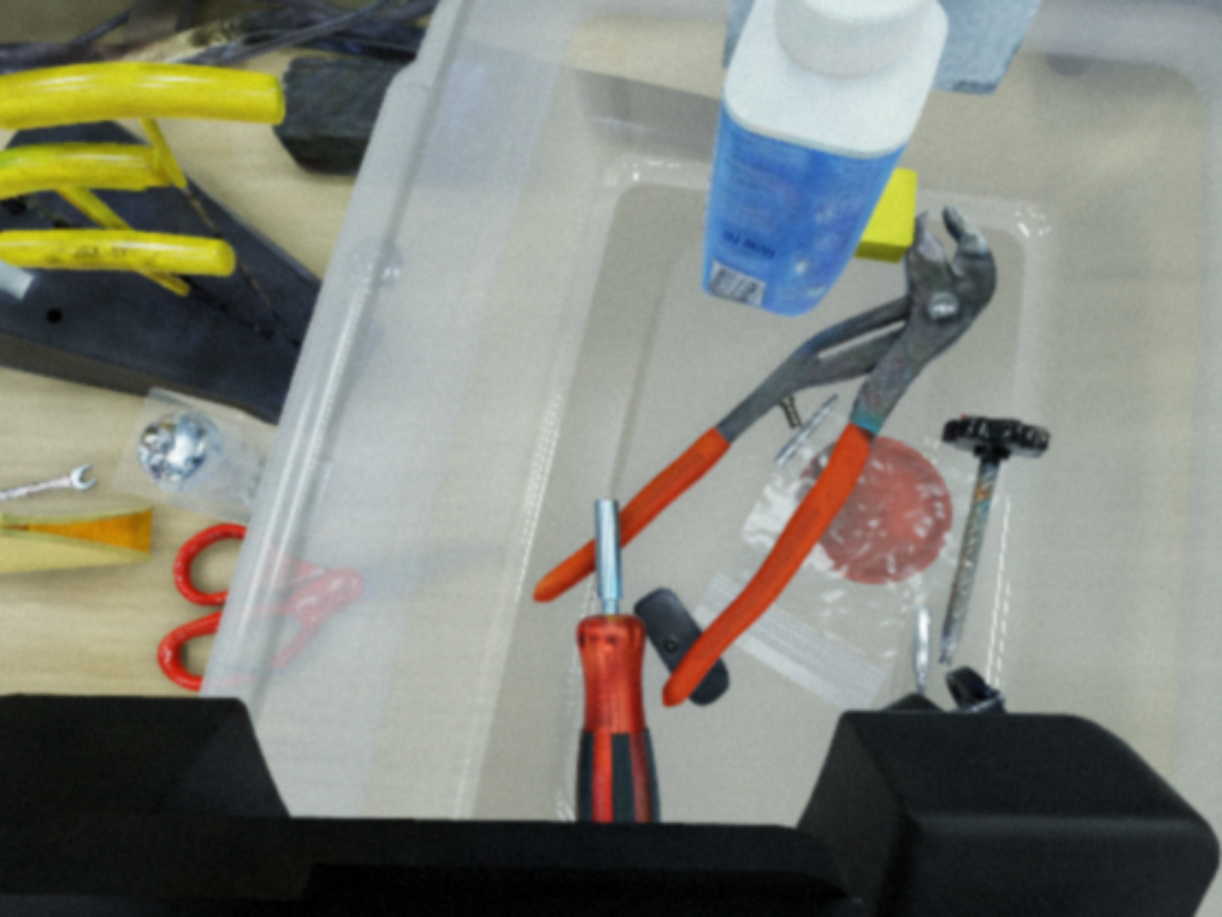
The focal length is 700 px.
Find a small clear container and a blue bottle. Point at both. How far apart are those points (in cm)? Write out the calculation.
Small clear container: at (176, 450), depth: about 24.6 cm
Blue bottle: at (850, 132), depth: about 19.9 cm
Offset in the image plane: about 23.6 cm
Depth offset = 24.6 - 19.9 = 4.7 cm
Straight-line distance = sqrt(offset in the image plane^2 + depth offset^2) = sqrt(23.6^2 + 4.7^2) = 24.1 cm
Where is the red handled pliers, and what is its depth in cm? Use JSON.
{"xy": [972, 270], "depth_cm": 29.1}
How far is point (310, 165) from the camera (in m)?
0.352
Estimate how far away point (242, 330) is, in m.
0.323
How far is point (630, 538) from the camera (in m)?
0.293
